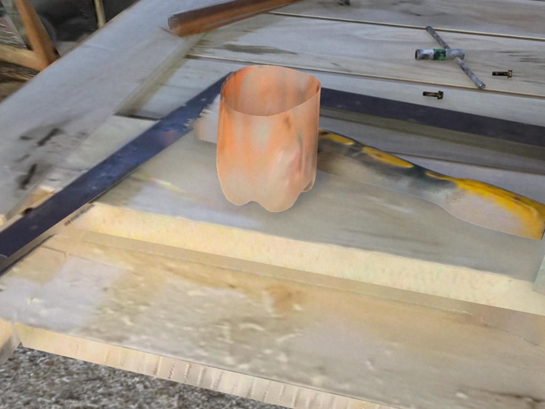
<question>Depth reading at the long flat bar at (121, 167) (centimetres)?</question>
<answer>59.5 centimeters.</answer>
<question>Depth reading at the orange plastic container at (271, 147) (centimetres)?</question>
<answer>49.0 centimeters.</answer>
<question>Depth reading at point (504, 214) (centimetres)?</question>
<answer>48.4 centimeters.</answer>
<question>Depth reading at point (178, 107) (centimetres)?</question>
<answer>69.5 centimeters.</answer>
